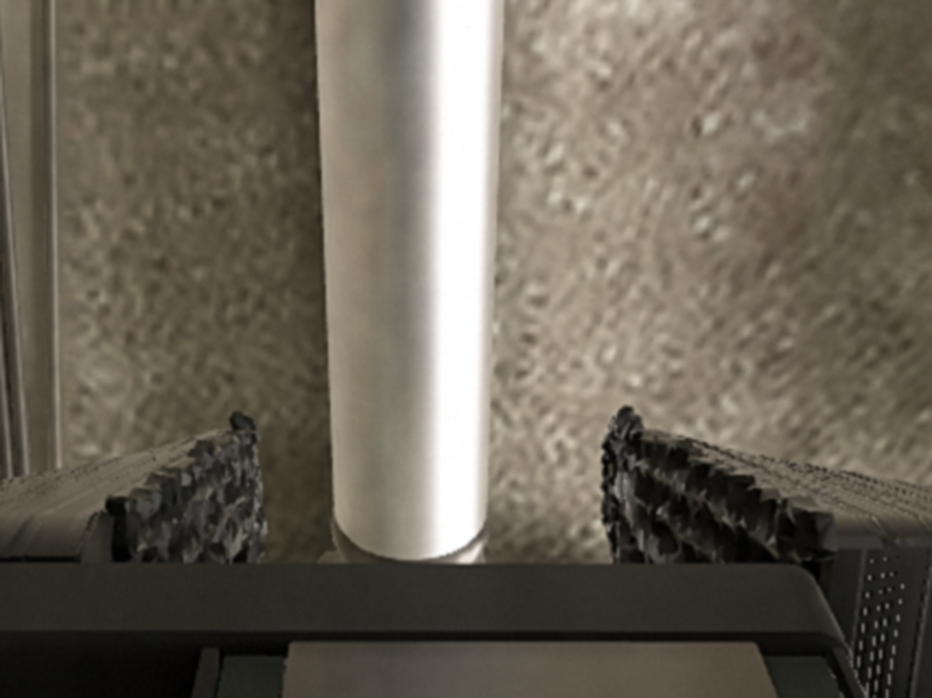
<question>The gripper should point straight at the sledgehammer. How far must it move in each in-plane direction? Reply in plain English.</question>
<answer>That's 0.2 cm to the left and 3.6 cm up.</answer>
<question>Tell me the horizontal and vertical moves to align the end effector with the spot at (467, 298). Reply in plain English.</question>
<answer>Correction is 0.4 cm to the right and 1.8 cm up.</answer>
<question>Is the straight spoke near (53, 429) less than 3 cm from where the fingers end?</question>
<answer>No.</answer>
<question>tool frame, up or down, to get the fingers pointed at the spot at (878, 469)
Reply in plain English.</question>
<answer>To aim directly at the spot at (878, 469), the end effector must shift, in its own frame, down.</answer>
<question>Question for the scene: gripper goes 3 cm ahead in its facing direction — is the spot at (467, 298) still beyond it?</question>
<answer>No.</answer>
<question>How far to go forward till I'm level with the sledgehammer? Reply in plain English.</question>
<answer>Looks like 0.9 cm.</answer>
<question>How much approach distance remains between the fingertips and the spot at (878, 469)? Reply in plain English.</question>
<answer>I'd say 5.1 cm.</answer>
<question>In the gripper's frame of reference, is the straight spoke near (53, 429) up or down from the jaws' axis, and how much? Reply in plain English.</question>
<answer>For the arm to point straight at the straight spoke near (53, 429), its up/down shift in the tool frame is 1.3 cm down.</answer>
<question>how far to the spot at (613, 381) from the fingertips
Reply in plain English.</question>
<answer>approx 5.5 cm</answer>
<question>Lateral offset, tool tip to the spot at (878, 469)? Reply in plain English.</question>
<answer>Close to 7.6 cm to the right.</answer>
